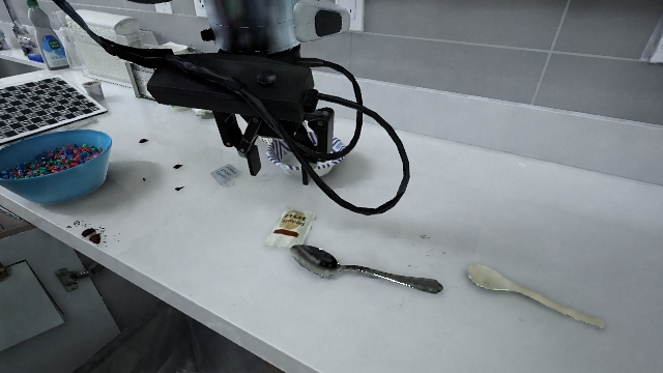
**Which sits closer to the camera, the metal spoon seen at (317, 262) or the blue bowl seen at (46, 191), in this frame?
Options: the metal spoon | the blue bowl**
the metal spoon

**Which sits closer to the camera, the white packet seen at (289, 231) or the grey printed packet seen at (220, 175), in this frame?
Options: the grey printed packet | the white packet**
the white packet

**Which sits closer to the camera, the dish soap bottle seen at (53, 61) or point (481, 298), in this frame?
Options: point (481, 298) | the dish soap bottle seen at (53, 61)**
point (481, 298)

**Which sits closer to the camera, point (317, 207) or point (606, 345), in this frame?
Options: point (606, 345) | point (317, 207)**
point (606, 345)

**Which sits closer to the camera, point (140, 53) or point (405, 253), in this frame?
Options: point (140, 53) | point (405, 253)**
point (140, 53)

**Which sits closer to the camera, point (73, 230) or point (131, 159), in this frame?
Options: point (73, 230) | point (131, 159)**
point (73, 230)

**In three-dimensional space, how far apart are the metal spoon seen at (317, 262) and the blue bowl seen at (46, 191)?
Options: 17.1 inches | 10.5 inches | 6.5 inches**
17.1 inches

